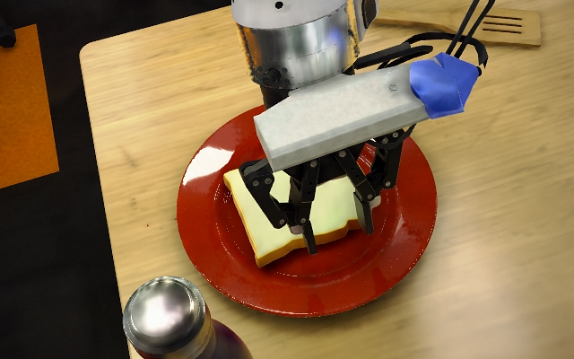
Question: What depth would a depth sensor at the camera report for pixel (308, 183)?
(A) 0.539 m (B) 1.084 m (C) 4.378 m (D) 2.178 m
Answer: (A) 0.539 m

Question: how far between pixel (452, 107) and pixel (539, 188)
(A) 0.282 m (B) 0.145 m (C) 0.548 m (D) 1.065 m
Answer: (A) 0.282 m

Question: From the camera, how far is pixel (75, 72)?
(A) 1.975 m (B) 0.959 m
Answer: (A) 1.975 m

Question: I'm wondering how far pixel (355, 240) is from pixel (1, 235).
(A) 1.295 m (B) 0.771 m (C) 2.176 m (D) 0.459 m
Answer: (A) 1.295 m

